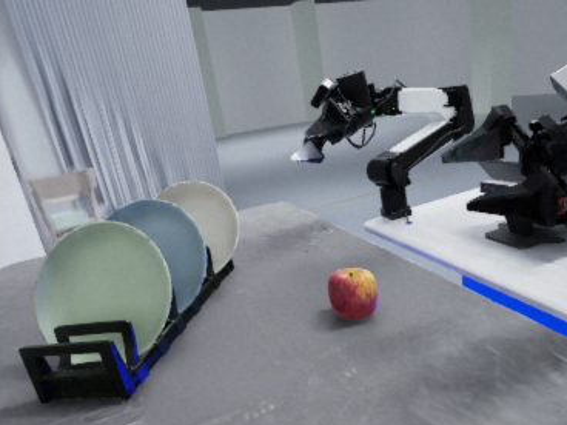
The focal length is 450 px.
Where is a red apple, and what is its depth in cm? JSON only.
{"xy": [353, 301], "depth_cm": 61.8}
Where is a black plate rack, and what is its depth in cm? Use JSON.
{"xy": [80, 384], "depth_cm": 54.2}
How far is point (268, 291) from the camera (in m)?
0.775
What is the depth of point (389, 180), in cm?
101.3
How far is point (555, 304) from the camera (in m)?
0.620
